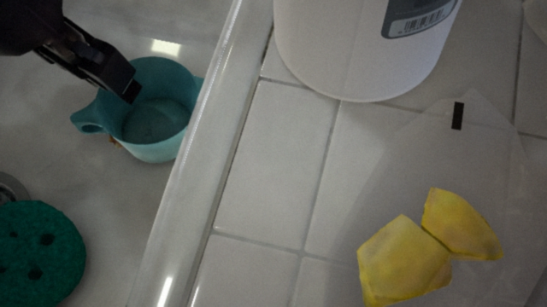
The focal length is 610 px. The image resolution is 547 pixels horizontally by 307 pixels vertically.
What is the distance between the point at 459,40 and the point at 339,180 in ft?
0.45

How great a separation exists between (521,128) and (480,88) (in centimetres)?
3.7

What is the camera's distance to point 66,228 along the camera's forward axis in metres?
0.54

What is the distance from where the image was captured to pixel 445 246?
33.0cm

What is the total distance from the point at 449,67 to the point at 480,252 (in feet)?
0.45

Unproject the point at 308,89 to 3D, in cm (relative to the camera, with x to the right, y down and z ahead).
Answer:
(2.3, -4.2, 40.6)

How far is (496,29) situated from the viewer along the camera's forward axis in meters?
0.43

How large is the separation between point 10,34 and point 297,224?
0.829 ft

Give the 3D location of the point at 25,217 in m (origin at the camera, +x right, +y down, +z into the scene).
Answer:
(-0.217, 0.057, 0.536)

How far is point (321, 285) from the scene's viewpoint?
1.135 ft

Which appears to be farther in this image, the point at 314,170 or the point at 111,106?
the point at 111,106

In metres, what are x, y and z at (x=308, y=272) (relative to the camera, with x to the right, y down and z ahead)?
(0.020, 0.068, 0.349)

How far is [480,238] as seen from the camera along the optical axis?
0.34 meters

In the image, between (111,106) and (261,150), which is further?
(111,106)

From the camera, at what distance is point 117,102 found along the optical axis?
60.0 centimetres

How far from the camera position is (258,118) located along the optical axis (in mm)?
395

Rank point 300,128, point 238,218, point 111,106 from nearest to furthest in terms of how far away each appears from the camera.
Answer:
point 238,218 → point 300,128 → point 111,106

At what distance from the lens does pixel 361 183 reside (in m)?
0.37

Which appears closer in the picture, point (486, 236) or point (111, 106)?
point (486, 236)

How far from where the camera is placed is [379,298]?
1.035ft

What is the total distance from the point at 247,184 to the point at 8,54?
0.736 ft

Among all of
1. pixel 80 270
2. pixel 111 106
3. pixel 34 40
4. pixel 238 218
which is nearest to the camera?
pixel 238 218

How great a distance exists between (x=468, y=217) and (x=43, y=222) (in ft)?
1.20
